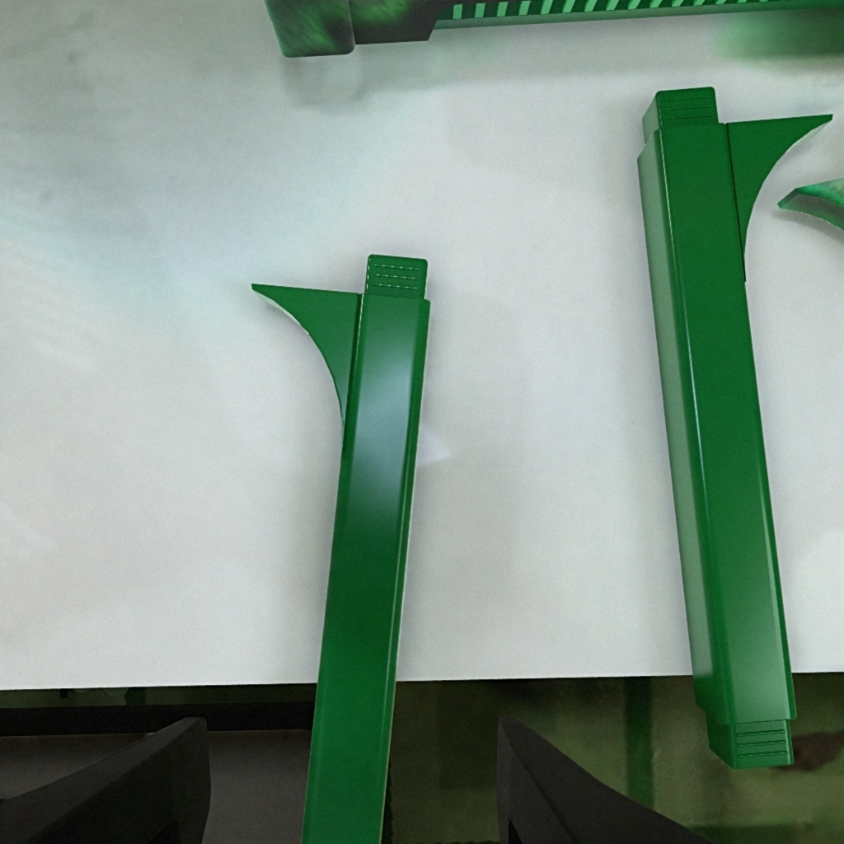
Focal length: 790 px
Prompt: whats the distance gripper tips -> the green leg post at pixel <367, 338>
Response: 0.109 metres

Prompt: The surface at <747, 548> and the surface at <747, 178>, which one is more close to the robot fingers?
Response: The surface at <747, 548>

Prompt: The surface at <685, 414> is to the right of the end effector, true? (yes/no)
Response: Yes

Prompt: How much further along its pointing direction must the tool tip go to reach the level of the surface at <685, 414>?
Response: 0.092 metres

Prompt: To get the surface at <685, 414> straight ahead of the gripper, up or down in its camera view?
Response: Up

